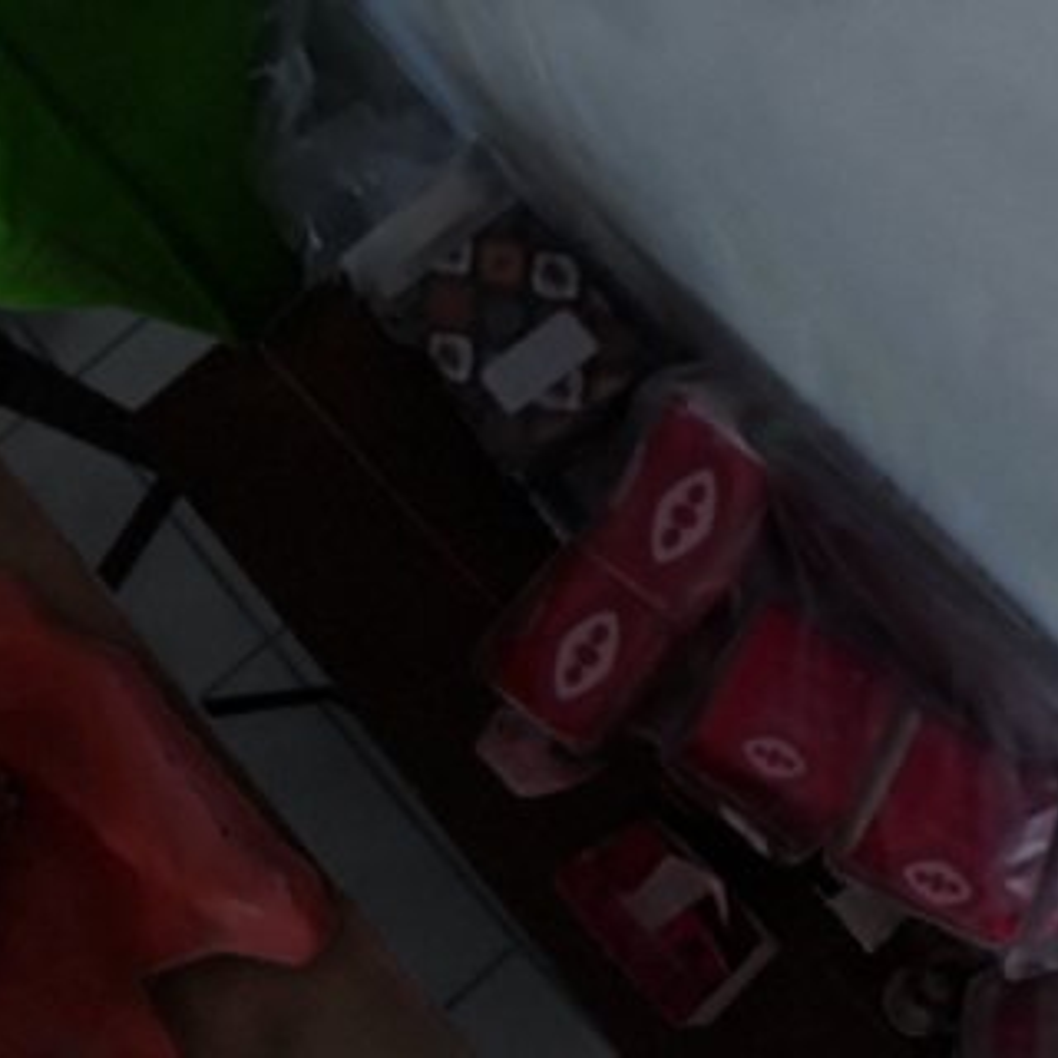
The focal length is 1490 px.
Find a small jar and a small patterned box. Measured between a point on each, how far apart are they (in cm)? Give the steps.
Small jar: pixel (910, 1010), depth: about 89.3 cm
Small patterned box: pixel (537, 371), depth: about 96.8 cm
Difference across the image: about 45.4 cm
Depth difference = 96.8 - 89.3 = 7.5 cm
Total distance = sqrt(difference across the image^2 + depth difference^2) = sqrt(45.4^2 + 7.5^2) = 46.0 cm
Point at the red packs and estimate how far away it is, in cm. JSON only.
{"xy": [986, 788], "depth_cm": 80.9}
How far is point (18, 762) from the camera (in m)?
0.71
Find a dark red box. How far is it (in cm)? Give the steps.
Position in the image: (689, 963)
Opposite edges: (618, 959), (713, 874)
Size in pixels = sqrt((713 - 618)^2 + (959 - 874)^2) = 127 px
Real size: about 7.2 cm
Distance = focal length * real size / size in pixels = 1490 * 7.2 / 127 = 84.5 cm
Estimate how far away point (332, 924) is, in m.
0.68
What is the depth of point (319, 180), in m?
1.09
